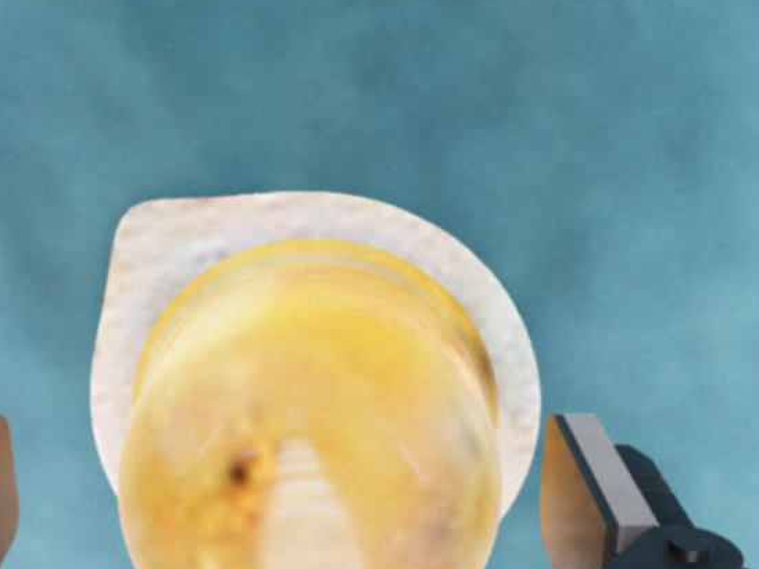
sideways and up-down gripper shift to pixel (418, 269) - 2.5 centimetres to the right, then 2.2 centimetres up
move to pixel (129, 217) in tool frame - 2.9 centimetres to the left, then 3.2 centimetres up, then 3.3 centimetres forward
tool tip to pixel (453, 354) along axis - 0.7 centimetres
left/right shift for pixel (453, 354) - 2.9 centimetres to the right
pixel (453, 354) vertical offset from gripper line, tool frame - 1.4 centimetres up
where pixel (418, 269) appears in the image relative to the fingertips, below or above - above
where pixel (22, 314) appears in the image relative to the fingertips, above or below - above
